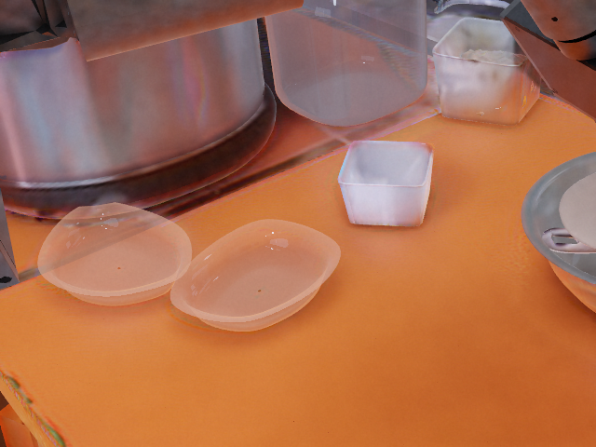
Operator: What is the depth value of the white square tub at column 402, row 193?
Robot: 999 millimetres.
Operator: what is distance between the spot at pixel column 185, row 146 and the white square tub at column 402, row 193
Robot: 234 millimetres.
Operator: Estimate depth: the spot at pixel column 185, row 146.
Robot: 1095 millimetres.
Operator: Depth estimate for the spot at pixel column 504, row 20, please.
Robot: 696 millimetres.
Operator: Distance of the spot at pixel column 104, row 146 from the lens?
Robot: 1060 millimetres.
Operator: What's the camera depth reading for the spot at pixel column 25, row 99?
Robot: 1034 millimetres.
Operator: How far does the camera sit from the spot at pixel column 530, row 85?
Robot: 1183 millimetres.
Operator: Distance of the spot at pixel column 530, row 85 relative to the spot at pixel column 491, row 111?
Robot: 52 millimetres.
